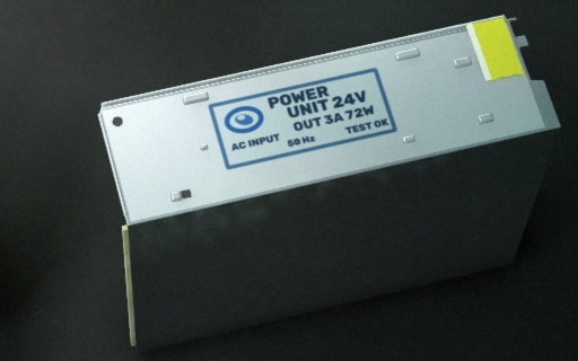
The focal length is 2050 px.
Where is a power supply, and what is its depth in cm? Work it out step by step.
Position in the image: (229, 220)
Opposite edges: (122, 227), (558, 131)
Size in the image = sqrt((558 - 122)^2 + (227 - 131)^2) = 446 px
Physical size: about 12.7 cm
Depth = focal length * physical size / size in the image = 2050 * 12.7 / 446 = 58.4 cm
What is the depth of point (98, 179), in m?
0.677
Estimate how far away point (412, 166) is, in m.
0.576
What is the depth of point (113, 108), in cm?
57.6
